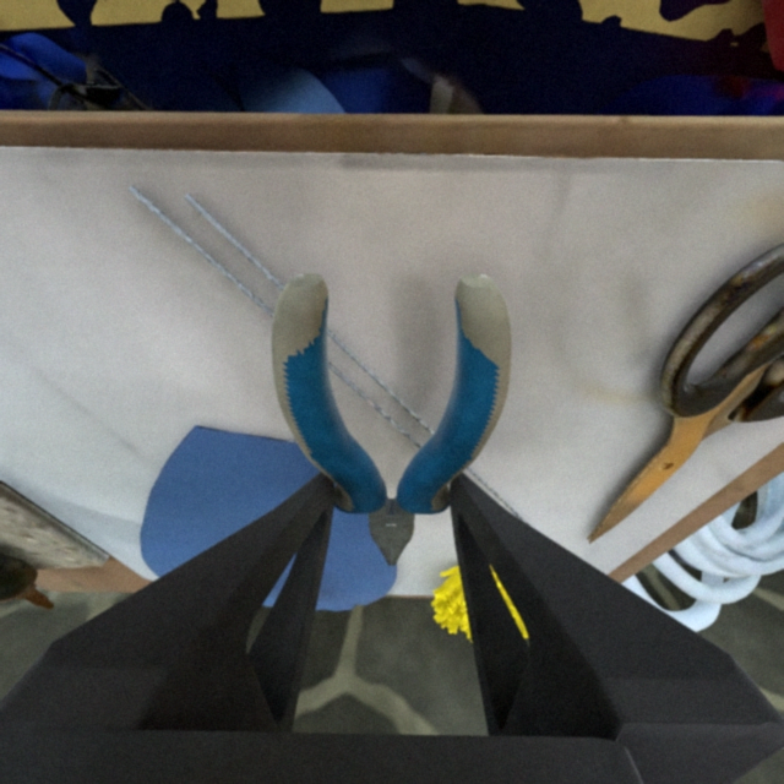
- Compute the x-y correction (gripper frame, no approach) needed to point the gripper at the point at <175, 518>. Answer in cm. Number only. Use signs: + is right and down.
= [-13.9, +7.6]
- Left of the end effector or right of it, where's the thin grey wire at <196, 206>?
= left
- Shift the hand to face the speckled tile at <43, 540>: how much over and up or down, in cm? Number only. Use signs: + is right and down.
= [-23.5, +9.7]
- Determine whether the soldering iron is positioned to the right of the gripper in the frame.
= No
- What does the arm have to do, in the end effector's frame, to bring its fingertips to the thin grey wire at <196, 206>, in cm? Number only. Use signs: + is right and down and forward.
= [-5.3, -8.9, +0.7]
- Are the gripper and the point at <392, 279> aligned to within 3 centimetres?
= No
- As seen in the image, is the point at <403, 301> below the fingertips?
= No
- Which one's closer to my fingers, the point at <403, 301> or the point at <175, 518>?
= point at <403, 301>
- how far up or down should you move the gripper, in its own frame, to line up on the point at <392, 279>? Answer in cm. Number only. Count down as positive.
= -7.0
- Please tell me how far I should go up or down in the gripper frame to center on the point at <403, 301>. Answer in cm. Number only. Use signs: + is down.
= -6.3
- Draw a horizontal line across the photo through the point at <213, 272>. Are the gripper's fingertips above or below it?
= Below
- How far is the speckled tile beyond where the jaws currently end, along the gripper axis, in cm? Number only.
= 4.8
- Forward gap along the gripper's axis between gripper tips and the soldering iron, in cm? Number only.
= 4.7
